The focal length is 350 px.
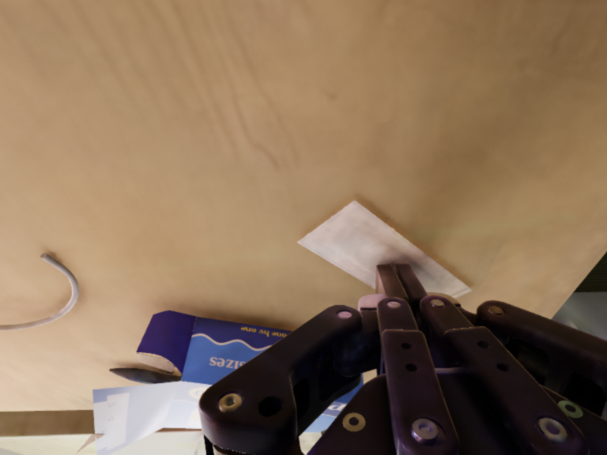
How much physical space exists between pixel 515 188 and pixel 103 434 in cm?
22.9

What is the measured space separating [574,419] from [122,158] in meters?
0.156

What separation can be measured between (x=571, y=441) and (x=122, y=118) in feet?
0.483

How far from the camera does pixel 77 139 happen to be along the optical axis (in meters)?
0.127

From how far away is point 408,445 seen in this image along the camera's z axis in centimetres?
6.5

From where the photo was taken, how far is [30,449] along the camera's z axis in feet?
2.095

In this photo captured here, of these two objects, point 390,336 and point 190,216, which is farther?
point 190,216

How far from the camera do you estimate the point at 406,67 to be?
0.330ft

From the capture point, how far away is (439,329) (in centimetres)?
10.6

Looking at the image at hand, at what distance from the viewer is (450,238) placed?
15.2 cm

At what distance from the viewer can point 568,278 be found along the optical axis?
16.9 cm

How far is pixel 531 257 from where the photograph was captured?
0.520ft

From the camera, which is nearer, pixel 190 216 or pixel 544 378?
pixel 544 378

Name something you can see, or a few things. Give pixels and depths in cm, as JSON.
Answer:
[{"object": "wrapped plaster", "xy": [345, 243], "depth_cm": 15.5}]

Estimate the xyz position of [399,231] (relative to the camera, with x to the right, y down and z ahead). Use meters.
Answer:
(0.043, 0.002, 0.151)

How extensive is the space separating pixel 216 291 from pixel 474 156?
0.469 ft

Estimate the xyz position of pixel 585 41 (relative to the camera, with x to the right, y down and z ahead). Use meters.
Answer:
(0.080, -0.053, 0.092)

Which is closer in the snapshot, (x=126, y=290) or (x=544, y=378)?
(x=544, y=378)
